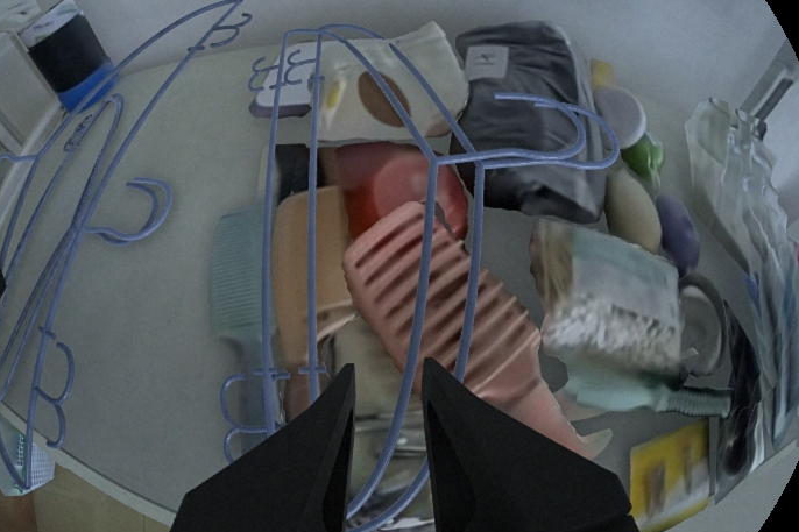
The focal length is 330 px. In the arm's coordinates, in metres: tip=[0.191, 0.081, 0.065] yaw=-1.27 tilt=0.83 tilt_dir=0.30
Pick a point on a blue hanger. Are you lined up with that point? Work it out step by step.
Blue hanger: at (476, 156)
Where the gripper would land if lowered vertically: (384, 386)
Offset right in the picture ≈ 0.061 m
Offset up in the picture ≈ 0.131 m
Picture right, in the arm's axes = (cos(yaw), sin(yaw)) = (cos(-1.27), sin(-1.27)) = (0.296, -0.955)
Picture up, in the arm's axes = (-sin(yaw), cos(yaw)) = (0.955, 0.296)
Move = offset right × picture right + offset up × picture up = 0.061 × (0.296, -0.955) + 0.131 × (0.955, 0.296) = (0.143, -0.019) m
Target = tip + move = (0.191, 0.081) + (0.143, -0.019) = (0.334, 0.062) m
Length of the move = √(0.143² + (-0.019)²) = 0.144 m
Lined up (within 0.02 m)? 0.144 ≥ 0.02, so no
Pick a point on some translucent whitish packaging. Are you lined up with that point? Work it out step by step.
Translucent whitish packaging: at (720, 150)
Where the gripper would land if lowered vertically: (384, 386)
Offset right in the picture ≈ 0.399 m
Offset up in the picture ≈ 0.192 m
Picture right, in the arm's axes = (cos(yaw), sin(yaw)) = (cos(-1.27), sin(-1.27)) = (0.296, -0.955)
Picture up, in the arm's axes = (-sin(yaw), cos(yaw)) = (0.955, 0.296)
Move = offset right × picture right + offset up × picture up = 0.399 × (0.296, -0.955) + 0.192 × (0.955, 0.296) = (0.301, -0.324) m
Target = tip + move = (0.191, 0.081) + (0.301, -0.324) = (0.492, -0.243) m
Length of the move = √(0.301² + (-0.324)²) = 0.442 m
Lined up (within 0.02 m)? 0.442 ≥ 0.02, so no
